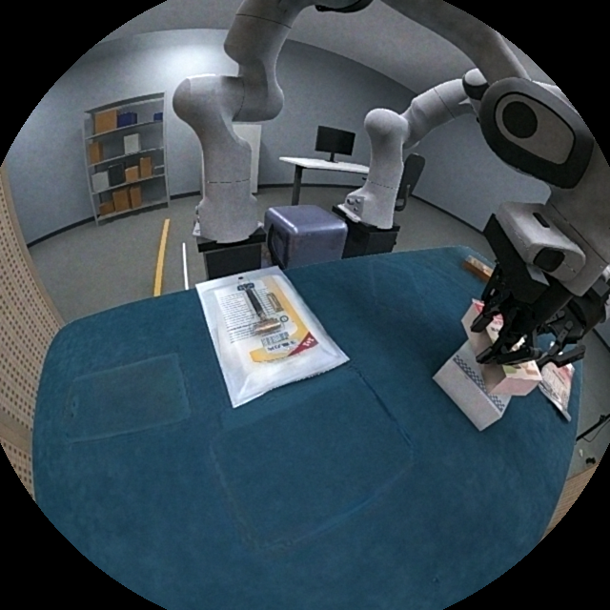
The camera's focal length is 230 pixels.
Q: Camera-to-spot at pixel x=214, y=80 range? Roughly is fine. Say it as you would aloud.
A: twenty-six centimetres
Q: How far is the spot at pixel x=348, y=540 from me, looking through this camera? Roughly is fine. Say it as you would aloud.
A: fourteen centimetres
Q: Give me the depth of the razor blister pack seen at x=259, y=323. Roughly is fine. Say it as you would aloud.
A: thirty-two centimetres
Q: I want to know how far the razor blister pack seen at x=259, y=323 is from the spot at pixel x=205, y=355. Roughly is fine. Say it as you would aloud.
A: nine centimetres
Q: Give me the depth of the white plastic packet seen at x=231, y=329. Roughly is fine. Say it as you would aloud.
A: thirty-two centimetres
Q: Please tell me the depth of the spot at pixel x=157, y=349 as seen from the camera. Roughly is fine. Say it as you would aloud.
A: twenty-eight centimetres
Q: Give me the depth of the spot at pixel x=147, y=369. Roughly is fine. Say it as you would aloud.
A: twenty-five centimetres
